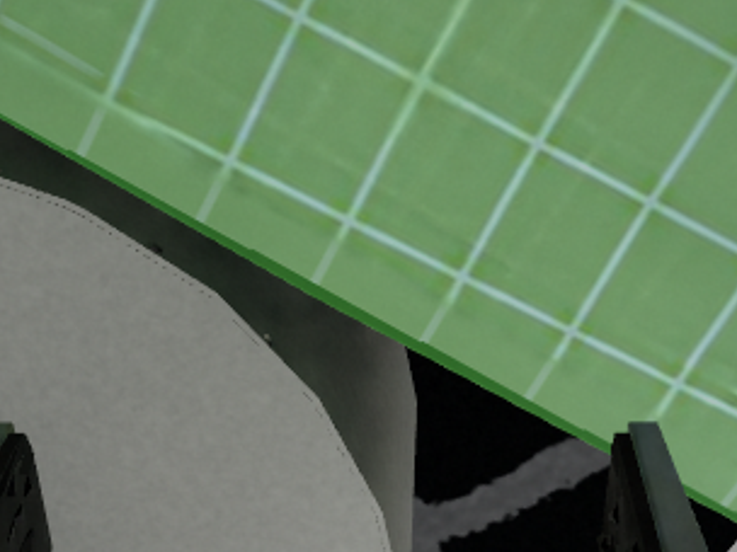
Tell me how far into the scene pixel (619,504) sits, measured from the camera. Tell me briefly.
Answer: The camera is separated from pixel (619,504) by 5.3 in.
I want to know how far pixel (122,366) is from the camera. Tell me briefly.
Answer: The distance between the lens and pixel (122,366) is 17.8 in.
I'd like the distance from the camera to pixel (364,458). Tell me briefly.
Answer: The estimated depth of pixel (364,458) from the camera is 18.9 in.
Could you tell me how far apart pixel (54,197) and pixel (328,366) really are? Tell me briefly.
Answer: In the real scene, pixel (54,197) and pixel (328,366) are separated by 5.7 in, point to point.
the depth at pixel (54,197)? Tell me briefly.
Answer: The z-distance from the camera to pixel (54,197) is 16.7 in.
